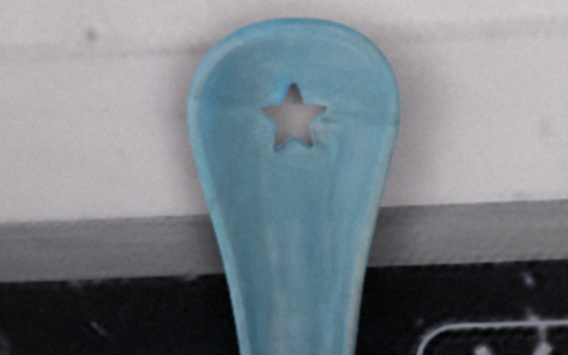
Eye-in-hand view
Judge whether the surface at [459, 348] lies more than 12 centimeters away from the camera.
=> yes
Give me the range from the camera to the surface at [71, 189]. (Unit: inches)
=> Estimated at 5.6 inches.
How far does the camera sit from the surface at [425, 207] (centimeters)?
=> The depth is 14.0 centimeters.
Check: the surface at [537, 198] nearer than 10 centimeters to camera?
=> no
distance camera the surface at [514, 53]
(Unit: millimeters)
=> Around 130 millimeters.
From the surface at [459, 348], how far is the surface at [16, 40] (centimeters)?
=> That's roughly 8.2 centimeters.
